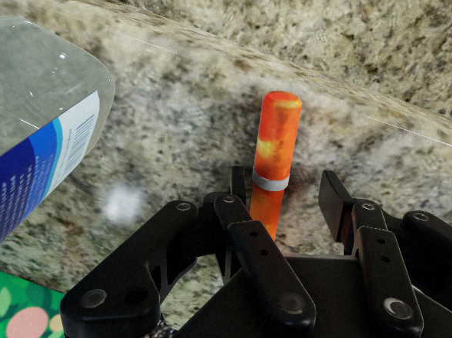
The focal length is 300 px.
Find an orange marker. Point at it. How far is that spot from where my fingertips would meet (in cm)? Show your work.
Where the fingertips would meet: pixel (280, 182), depth ≈ 17.2 cm
Orange marker: pixel (266, 190), depth ≈ 15.8 cm
Forward = object depth - fingertip depth = 15.8 - 17.2 = -1.4 cm
Right of the fingertips ≈ -0.9 cm
Down from the fingertips ≈ 0.3 cm
Straight-line distance = sqrt(forward^2 + right^2 + down^2) = sqrt((-1.4)^2 + (-0.9)^2 + 0.3^2) = 1.7 cm
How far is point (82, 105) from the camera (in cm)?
11.9
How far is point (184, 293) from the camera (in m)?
0.241
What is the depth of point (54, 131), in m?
0.103
